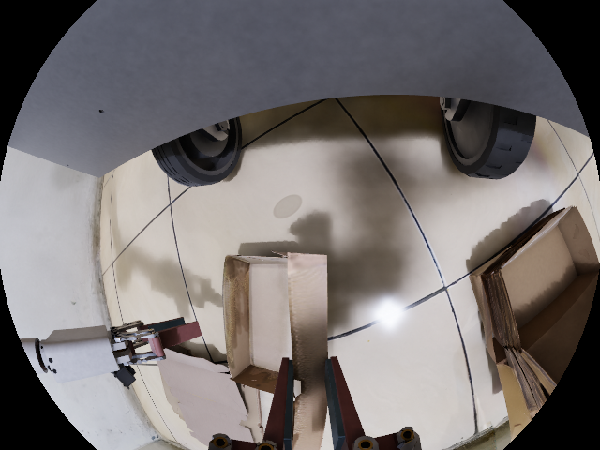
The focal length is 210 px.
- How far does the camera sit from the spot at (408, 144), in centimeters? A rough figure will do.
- about 26 centimeters
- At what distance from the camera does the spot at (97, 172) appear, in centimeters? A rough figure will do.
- about 17 centimeters
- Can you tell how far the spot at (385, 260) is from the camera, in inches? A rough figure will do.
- about 10 inches
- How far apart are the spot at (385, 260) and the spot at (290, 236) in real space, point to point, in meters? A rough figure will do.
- about 0.14 meters
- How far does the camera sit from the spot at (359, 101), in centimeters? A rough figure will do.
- about 29 centimeters
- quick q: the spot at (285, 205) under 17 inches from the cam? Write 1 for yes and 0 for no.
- 1
